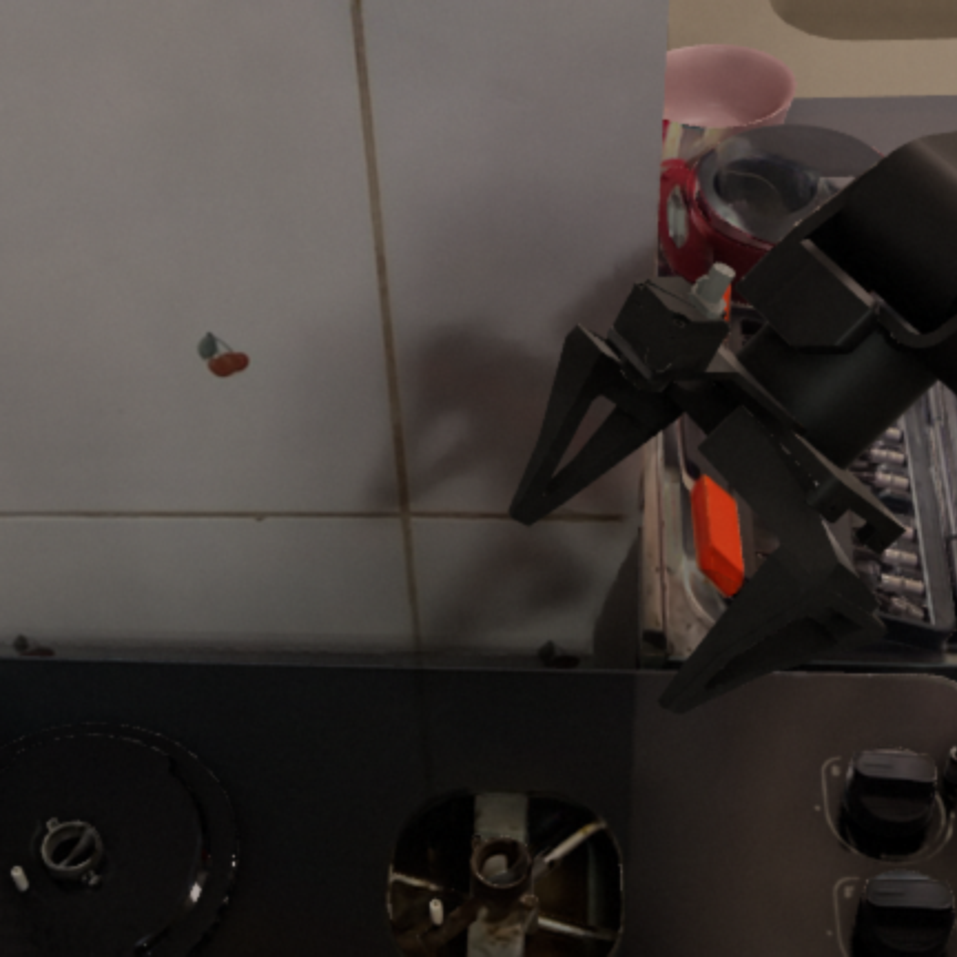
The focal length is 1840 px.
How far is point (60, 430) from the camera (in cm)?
103.2
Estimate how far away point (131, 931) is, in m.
0.874
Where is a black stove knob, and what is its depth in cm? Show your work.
Pixel: (885, 780)
Endpoints: (844, 791), (936, 791)
Span in pixels = 936 − 844 = 92 px
True span ≈ 4.2 cm
Depth = focal length × true span ÷ span in pixels = 1840 × 4.2 ÷ 92 = 84.0 cm
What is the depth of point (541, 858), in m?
0.898
